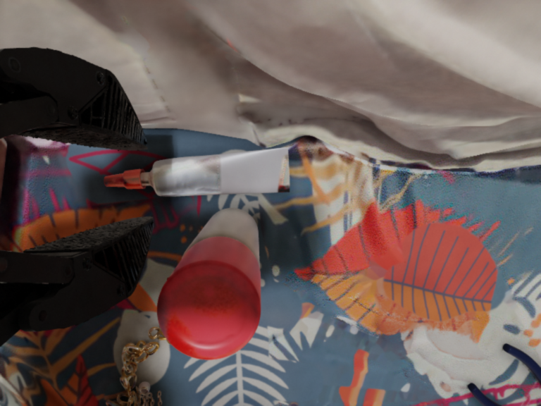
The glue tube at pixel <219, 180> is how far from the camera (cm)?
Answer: 24.4 cm
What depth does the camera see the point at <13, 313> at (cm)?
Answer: 10.0 cm
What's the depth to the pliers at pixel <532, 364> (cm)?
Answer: 27.2 cm
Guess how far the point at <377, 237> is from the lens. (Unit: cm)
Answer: 26.6 cm
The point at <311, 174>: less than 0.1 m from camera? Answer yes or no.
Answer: No
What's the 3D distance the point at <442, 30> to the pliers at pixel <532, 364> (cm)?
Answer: 27.7 cm
